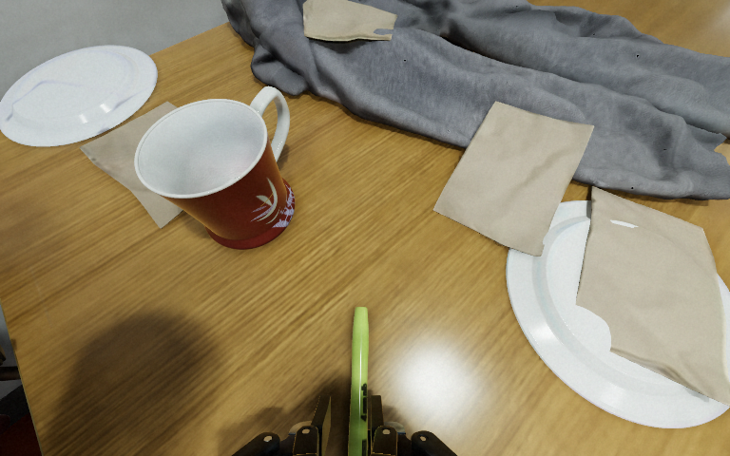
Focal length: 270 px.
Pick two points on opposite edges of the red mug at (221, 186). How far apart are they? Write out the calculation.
True size ≈ 12.7 cm
Edge pixels: (203, 99), (235, 249)
Size in the image = √((235 − 203)² + (249 − 99)²) = 153 px
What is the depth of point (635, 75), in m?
0.322
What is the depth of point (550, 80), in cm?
32.5
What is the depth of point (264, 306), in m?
0.237
